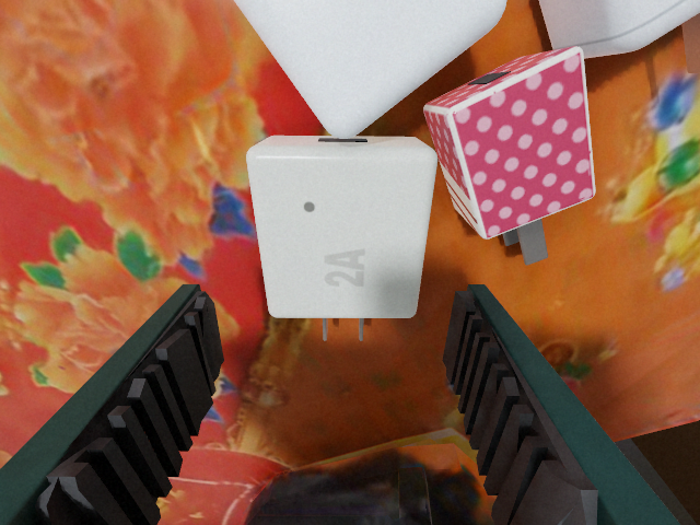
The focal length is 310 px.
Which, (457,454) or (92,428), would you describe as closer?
(92,428)

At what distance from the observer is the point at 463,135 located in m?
0.07

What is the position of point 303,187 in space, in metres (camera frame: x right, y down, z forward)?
(-0.011, -0.018, 0.073)

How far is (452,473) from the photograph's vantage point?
0.14 meters

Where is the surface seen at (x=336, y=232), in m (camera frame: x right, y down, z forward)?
(-0.003, -0.008, 0.079)

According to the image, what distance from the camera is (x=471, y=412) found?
0.06 metres

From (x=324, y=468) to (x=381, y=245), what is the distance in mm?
144

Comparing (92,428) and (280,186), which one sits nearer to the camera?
(92,428)

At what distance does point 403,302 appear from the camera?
8.9 centimetres

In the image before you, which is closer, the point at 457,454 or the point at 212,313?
the point at 212,313

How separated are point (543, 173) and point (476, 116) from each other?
0.069 ft

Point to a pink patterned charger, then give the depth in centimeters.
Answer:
[532,115], 6.5 centimeters

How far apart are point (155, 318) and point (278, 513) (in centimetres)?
16.2

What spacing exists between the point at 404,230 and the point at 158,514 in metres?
0.07

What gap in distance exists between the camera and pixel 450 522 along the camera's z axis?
0.14 m

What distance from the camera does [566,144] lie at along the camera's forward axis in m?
0.07

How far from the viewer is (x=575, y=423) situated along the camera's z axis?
0.142 feet

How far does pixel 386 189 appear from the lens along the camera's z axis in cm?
7.4
